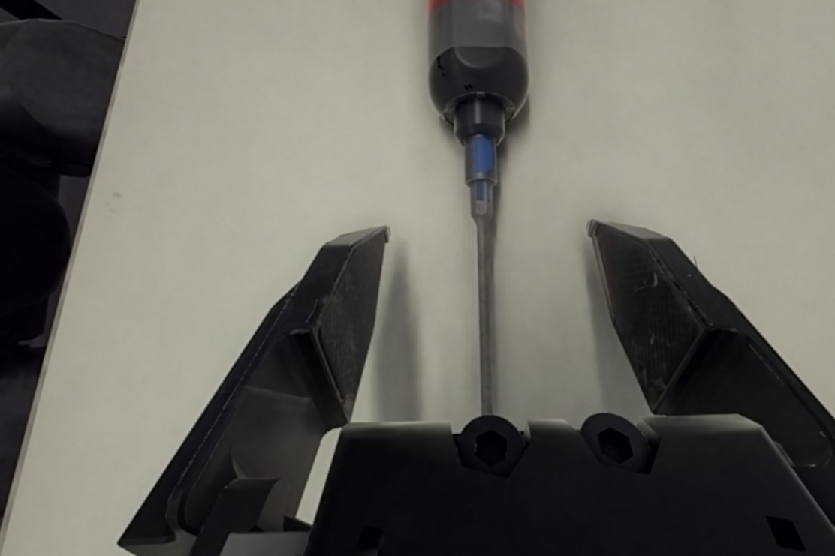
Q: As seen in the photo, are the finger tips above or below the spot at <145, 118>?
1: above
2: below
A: 2
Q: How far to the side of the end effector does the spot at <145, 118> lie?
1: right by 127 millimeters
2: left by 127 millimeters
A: 2
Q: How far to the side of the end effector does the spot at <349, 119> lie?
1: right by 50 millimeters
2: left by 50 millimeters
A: 2
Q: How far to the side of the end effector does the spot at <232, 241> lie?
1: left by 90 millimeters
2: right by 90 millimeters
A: 1
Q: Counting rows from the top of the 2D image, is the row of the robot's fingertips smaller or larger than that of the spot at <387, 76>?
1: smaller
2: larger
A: 2
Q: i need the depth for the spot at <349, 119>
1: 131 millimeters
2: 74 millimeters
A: 1
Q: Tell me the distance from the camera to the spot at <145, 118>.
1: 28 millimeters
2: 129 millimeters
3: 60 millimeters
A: 2
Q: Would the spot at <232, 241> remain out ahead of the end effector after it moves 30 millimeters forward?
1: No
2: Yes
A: 1
